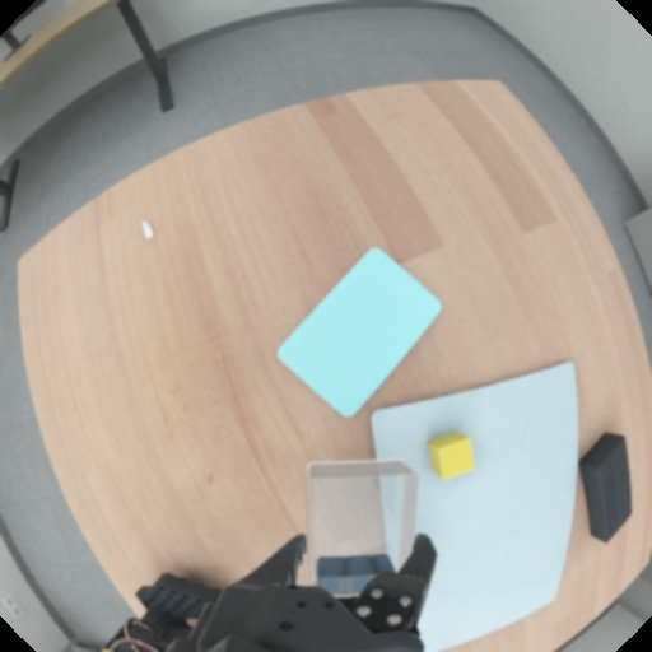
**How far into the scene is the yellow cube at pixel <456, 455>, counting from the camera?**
~17.3 cm

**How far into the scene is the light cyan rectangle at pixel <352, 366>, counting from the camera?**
~20.8 cm

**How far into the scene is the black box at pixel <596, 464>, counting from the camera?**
~17.4 cm

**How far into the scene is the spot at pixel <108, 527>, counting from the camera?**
~18.6 cm

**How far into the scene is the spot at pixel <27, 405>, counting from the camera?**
~90.4 cm

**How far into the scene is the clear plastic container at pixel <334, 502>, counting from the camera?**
~15.0 cm

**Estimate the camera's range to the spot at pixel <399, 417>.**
~20.1 cm

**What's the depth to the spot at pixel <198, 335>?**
~21.2 cm

